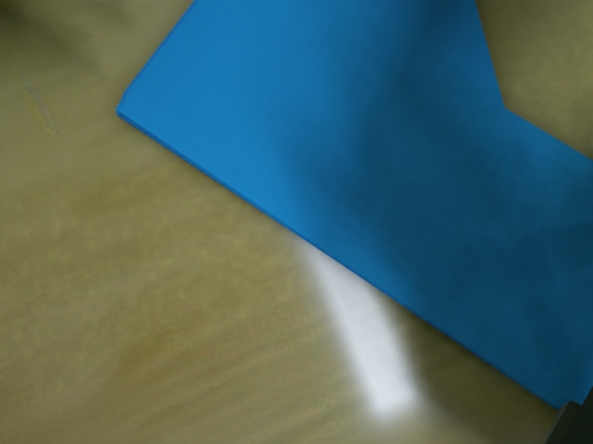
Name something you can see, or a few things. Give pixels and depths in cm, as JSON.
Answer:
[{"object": "blue paper sheet", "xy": [351, 111], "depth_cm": 15.5}]

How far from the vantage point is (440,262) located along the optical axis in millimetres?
146

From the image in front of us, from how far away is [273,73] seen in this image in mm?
156

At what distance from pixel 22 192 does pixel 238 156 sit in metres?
0.09

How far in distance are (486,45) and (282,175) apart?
0.10 m

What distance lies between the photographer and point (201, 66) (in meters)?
0.16

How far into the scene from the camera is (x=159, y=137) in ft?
0.50

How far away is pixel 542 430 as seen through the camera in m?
0.14

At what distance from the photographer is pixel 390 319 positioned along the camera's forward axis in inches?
5.80

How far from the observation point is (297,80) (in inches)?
6.15

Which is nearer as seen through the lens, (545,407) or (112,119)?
(545,407)

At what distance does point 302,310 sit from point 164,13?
0.436 ft

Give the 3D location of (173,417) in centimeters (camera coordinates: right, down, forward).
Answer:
(-4.3, 6.9, 14.4)

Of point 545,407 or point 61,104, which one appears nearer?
point 545,407

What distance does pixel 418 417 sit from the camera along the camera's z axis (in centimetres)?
14.2

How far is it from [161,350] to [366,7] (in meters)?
0.15

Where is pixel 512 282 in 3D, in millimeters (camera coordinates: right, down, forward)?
(77, 22, 146)
